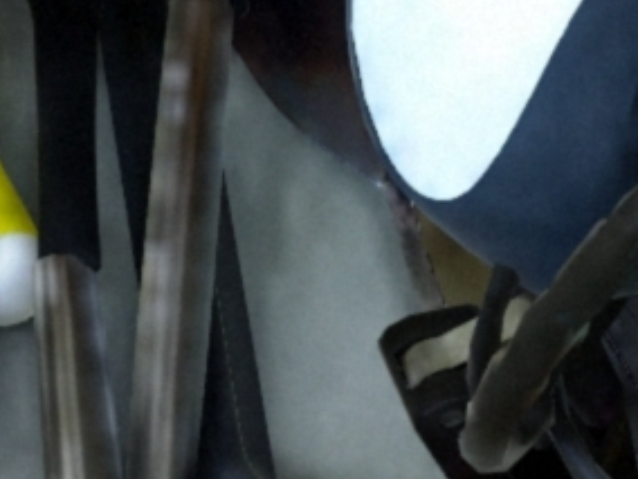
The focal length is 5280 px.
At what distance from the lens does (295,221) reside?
138.3 cm

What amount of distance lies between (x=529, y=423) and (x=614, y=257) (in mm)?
97

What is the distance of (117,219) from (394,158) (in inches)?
17.66

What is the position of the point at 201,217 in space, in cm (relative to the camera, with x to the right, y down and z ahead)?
(-3.0, -0.6, 133.3)

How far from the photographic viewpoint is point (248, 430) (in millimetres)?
1331

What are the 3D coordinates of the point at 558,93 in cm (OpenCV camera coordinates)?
(4.0, -2.4, 88.0)

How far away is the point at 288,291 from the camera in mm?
1368

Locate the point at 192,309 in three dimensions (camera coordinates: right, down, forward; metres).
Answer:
(-0.032, 0.017, 1.321)

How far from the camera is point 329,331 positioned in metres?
1.363

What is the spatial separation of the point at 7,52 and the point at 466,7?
51.8 cm

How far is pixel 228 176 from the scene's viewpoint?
138.8cm

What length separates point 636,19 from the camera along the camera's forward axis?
0.860 metres

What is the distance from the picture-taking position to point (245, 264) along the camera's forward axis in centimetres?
137.1

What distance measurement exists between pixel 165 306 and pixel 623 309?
30.8 centimetres

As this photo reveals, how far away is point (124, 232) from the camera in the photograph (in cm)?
137.0

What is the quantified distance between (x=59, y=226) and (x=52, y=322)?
0.030 m

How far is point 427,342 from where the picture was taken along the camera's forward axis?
1126mm
